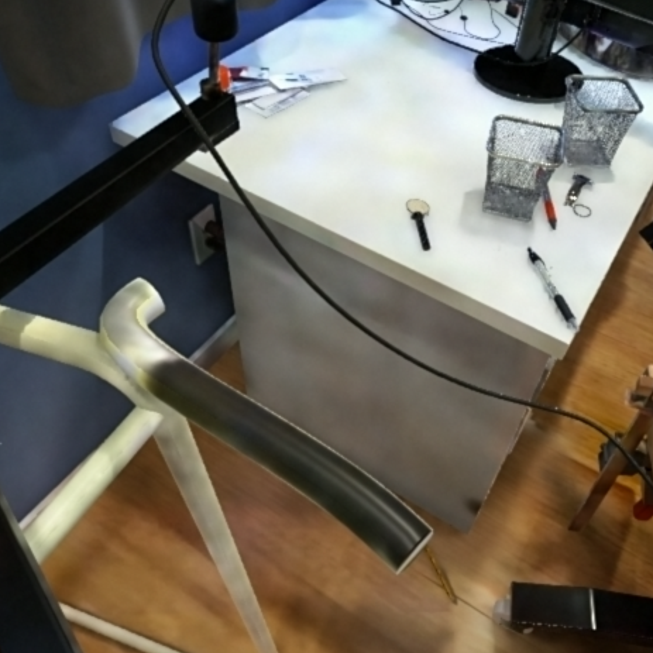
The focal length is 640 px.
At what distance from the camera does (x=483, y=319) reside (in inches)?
30.67

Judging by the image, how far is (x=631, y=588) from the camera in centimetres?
126.1

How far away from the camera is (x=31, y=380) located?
111.8cm

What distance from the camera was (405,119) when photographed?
1.017m

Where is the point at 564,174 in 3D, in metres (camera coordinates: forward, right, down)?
(0.930, 0.364, -0.232)

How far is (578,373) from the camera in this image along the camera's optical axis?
1.597m

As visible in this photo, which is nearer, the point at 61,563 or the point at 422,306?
the point at 422,306

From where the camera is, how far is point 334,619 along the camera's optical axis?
1233 mm

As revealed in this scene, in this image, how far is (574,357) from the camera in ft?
5.342

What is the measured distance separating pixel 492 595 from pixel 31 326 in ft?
3.780

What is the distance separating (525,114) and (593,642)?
98.2 cm

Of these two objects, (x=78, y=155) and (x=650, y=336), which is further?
(x=650, y=336)

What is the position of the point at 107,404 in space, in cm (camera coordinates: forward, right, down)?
(133.2, -43.5, 15.3)

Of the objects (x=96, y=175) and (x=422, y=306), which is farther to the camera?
(x=422, y=306)

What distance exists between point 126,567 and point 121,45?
3.174 feet

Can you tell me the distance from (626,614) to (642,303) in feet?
3.125

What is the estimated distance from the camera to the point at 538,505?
4.503 feet
